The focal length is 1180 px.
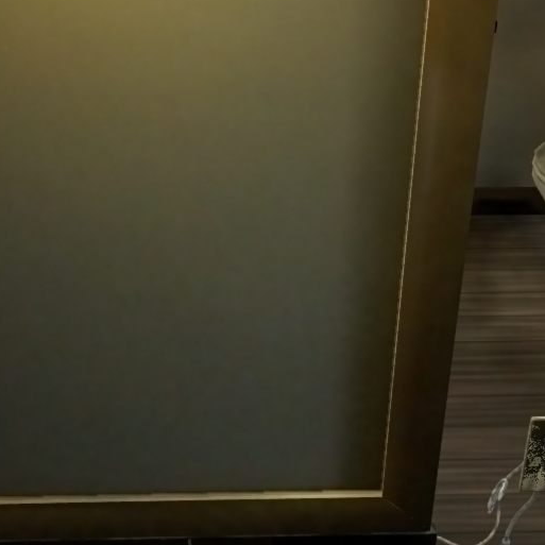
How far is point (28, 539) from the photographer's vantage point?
142.5cm

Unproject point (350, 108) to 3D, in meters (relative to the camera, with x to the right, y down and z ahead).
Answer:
(0.074, -0.157, 1.139)

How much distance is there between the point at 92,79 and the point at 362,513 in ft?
2.08

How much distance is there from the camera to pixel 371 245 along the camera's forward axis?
1224 millimetres

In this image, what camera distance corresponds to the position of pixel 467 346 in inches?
131.76

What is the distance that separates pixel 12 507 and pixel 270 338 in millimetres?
387

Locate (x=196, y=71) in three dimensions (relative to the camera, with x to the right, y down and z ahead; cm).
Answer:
(-7.2, -18.8, 111.1)

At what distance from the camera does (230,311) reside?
1262mm

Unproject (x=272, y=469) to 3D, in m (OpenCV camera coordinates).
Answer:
(0.000, 0.232, 1.388)

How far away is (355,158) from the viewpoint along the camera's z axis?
3.833 feet

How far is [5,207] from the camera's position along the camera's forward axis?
1.18m

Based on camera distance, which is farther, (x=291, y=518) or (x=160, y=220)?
(x=291, y=518)

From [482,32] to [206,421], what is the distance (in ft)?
1.75

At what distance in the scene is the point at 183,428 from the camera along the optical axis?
134.8 centimetres

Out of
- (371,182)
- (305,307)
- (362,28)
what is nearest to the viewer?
(362,28)

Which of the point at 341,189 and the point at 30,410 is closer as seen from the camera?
the point at 341,189

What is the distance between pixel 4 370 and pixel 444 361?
1.590ft

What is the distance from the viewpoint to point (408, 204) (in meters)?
1.20

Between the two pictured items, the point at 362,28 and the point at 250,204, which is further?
the point at 250,204

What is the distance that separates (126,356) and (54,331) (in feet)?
0.27

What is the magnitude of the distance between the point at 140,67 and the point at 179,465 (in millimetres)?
500

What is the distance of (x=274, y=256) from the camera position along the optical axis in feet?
4.02

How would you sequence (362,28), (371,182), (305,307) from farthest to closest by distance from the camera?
(305,307)
(371,182)
(362,28)
